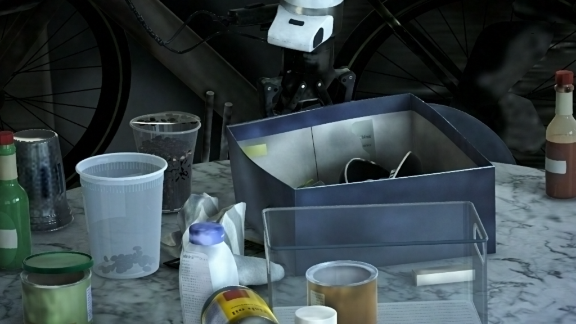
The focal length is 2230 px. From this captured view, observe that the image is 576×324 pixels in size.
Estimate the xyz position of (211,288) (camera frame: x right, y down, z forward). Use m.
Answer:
(-0.088, 0.145, 2.557)

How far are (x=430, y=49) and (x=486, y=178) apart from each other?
2.178 metres

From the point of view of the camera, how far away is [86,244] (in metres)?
2.939

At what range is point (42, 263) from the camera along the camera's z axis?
266.1 centimetres

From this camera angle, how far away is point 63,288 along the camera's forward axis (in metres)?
2.604

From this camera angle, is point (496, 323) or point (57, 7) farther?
point (57, 7)

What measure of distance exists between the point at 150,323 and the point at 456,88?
2377 mm

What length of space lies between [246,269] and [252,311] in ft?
0.915

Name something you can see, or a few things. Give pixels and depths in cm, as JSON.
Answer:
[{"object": "bicycle", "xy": [521, 133], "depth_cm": 498.0}, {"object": "large translucent plastic container", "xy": [125, 247], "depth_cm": 278.5}, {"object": "green lid", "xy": [79, 259], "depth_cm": 267.6}]

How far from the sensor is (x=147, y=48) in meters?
4.906

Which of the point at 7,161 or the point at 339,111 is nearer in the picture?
the point at 7,161

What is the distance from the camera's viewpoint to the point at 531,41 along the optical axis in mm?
4875

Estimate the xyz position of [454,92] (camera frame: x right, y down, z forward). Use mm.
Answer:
(370, -154, 4943)

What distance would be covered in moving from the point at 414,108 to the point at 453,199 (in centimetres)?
29.8

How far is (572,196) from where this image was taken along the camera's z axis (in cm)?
306.8

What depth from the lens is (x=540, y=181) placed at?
10.350 feet

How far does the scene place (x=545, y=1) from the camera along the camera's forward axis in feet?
15.939

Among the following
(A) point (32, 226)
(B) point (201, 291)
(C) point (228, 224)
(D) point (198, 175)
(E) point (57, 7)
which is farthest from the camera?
(E) point (57, 7)
